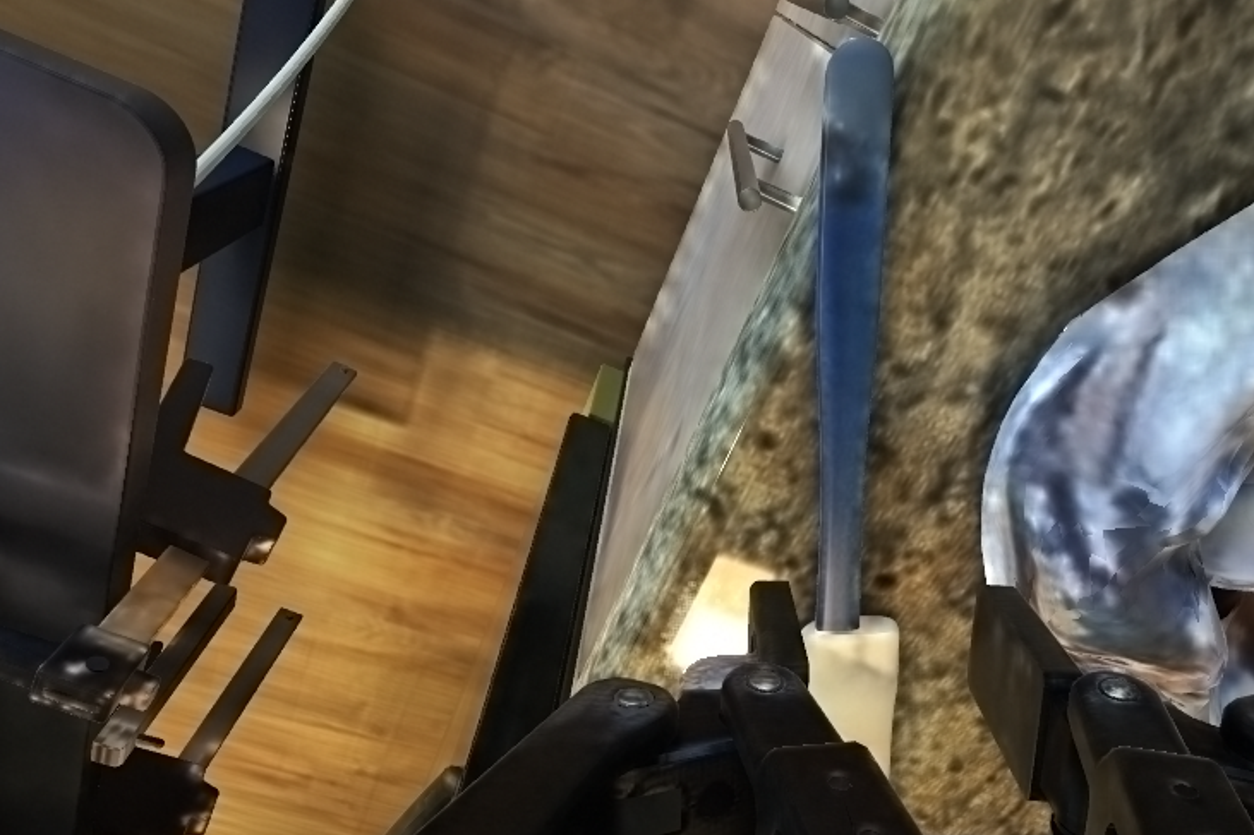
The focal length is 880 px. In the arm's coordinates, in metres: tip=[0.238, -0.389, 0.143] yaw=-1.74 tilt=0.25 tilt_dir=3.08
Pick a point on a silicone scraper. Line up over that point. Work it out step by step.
Silicone scraper: at (844, 336)
Going straight down, the gripper lands at: (819, 407)
Gap right in the picture ≈ 0.005 m
Gap up in the picture ≈ 0.022 m
Picture right, in the arm's axes = (cos(yaw), sin(yaw)) = (cos(-1.74), sin(-1.74)) = (-0.168, -0.986)
Picture up, in the arm's axes = (-sin(yaw), cos(yaw)) = (0.986, -0.168)
Move = gap right × picture right + gap up × picture up = 0.005 × (-0.168, -0.986) + 0.022 × (0.986, -0.168) = (0.021, -0.009) m
New position = tip + move = (0.238, -0.389) + (0.021, -0.009) = (0.259, -0.398) m
Length of the move = √(0.021² + (-0.009)²) = 0.023 m
Already lined up (within 0.02 m)? 0.023 ≥ 0.02, so no
